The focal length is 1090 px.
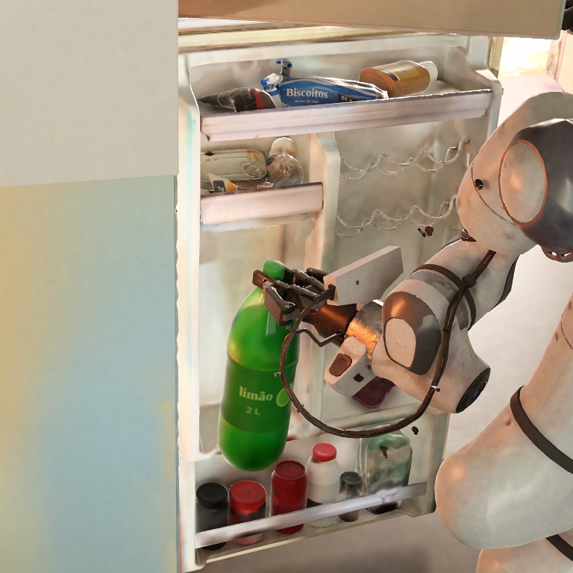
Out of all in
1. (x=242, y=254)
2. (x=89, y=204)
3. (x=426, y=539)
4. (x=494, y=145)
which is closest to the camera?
(x=89, y=204)

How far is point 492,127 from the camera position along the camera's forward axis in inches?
63.71

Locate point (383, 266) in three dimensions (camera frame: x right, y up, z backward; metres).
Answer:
(0.123, 0.025, -1.392)

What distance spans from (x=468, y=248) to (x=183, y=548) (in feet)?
2.667

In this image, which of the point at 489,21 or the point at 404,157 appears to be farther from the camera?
the point at 404,157

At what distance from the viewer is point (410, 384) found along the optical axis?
1340 mm

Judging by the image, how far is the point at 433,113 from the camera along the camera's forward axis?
1.574 m

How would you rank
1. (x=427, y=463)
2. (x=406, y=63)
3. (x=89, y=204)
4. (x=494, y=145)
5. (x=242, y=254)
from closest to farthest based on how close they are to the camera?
(x=89, y=204)
(x=494, y=145)
(x=406, y=63)
(x=242, y=254)
(x=427, y=463)

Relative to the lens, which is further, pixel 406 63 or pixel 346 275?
pixel 406 63

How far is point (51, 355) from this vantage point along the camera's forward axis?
1022mm

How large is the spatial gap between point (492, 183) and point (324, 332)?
42.7 cm

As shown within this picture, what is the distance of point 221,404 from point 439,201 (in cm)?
49.4

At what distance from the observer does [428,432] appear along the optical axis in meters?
1.945

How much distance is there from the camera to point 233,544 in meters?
1.919

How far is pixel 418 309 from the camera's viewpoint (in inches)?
49.65

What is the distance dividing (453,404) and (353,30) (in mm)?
576

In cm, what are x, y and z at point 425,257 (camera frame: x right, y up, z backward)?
(23.5, 5.0, -184.0)

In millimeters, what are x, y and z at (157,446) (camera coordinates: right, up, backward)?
(-131, -162, -1107)

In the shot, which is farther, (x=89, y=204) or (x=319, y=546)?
(x=319, y=546)

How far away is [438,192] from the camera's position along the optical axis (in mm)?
1773

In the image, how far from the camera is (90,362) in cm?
103.7

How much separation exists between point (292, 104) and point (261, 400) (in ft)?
1.388

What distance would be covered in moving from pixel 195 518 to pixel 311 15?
2.837 feet
